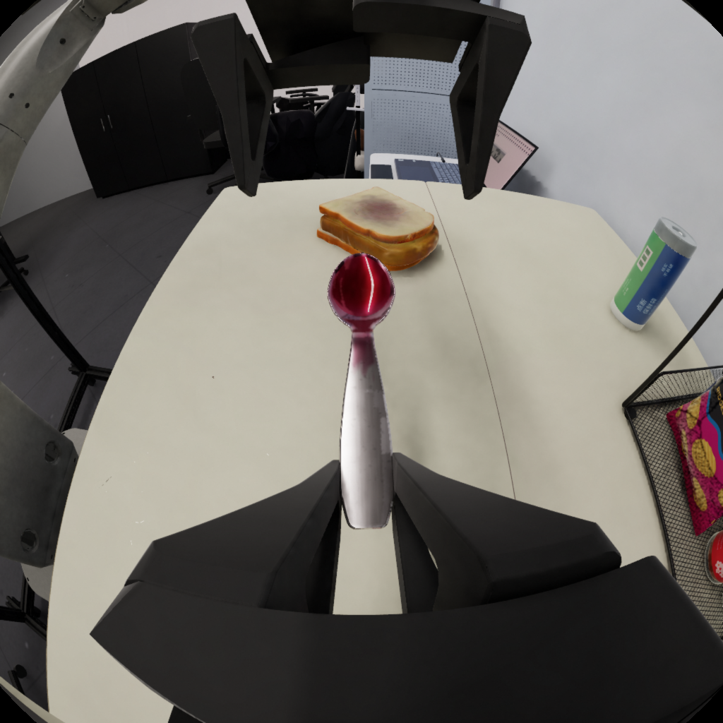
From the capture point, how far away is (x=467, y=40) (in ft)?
0.30

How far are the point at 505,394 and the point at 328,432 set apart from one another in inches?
6.50

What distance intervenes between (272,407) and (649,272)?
1.474 feet

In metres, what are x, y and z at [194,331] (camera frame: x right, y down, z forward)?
(-0.185, -0.033, 0.338)

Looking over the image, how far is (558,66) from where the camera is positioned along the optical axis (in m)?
0.56

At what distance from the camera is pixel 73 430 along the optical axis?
2.198 feet

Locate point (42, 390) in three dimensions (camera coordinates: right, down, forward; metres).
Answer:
(-1.625, 0.145, 1.148)

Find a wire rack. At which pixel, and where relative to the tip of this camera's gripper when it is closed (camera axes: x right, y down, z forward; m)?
[632, 413], offset (0.283, 0.017, 0.162)

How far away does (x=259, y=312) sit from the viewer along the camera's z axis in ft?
1.16

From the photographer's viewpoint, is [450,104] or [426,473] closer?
[426,473]

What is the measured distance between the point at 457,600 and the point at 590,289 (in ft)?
1.64

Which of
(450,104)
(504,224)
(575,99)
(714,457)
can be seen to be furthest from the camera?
(575,99)

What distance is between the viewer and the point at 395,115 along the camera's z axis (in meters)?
1.21

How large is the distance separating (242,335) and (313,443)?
144 millimetres

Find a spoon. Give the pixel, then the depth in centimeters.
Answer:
(354, 293), 15.4 centimeters

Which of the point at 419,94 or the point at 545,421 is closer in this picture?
the point at 545,421

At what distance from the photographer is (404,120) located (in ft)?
4.00

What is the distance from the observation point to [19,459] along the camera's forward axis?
226 mm

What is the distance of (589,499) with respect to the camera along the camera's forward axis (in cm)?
22.6
